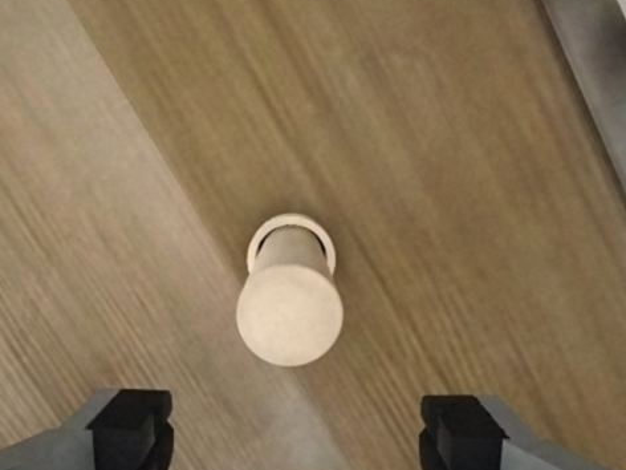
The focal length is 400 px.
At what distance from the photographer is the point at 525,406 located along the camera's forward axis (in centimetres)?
21.4

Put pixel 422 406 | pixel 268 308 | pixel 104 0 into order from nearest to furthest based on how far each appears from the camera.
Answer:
pixel 422 406
pixel 268 308
pixel 104 0

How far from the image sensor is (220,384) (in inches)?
8.09

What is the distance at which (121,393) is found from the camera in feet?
0.258

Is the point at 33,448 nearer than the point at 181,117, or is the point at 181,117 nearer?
the point at 33,448

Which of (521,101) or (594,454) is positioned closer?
(521,101)

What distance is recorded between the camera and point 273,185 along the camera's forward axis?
0.192m

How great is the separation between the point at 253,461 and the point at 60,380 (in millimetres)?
111

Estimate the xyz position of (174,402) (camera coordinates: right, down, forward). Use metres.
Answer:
(-0.074, 0.088, 0.206)

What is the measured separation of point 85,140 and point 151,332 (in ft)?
0.324

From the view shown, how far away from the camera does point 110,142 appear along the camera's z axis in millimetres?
185

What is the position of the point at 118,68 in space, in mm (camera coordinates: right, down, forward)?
(-89, -76, 180)

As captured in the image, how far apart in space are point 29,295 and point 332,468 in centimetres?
18.1

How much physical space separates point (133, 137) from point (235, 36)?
0.066 metres

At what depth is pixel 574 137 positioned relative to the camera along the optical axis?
195 millimetres

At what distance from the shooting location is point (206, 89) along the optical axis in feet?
0.603

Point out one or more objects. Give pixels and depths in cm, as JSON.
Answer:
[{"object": "tall wooden cylinder", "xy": [291, 279], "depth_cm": 10.8}, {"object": "wooden ring", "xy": [271, 223], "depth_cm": 18.0}]

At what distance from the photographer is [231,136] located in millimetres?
187
